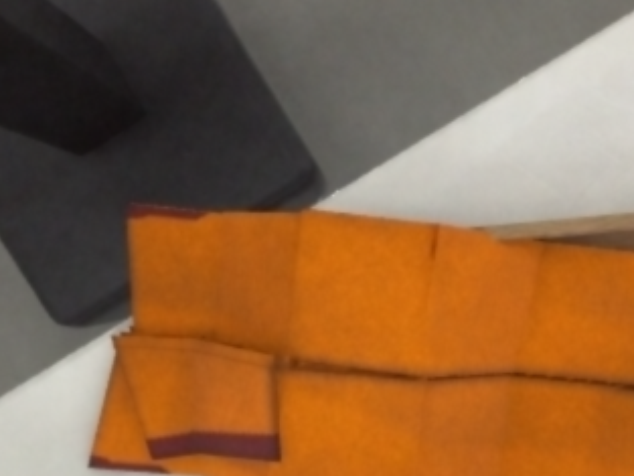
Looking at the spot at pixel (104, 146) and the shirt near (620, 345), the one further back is the spot at pixel (104, 146).
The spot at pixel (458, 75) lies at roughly 39.8 inches from the camera.
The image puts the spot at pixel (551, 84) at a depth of 10.0 inches.
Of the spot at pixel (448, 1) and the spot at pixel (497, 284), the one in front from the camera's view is the spot at pixel (497, 284).
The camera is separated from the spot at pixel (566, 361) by 8.7 inches.
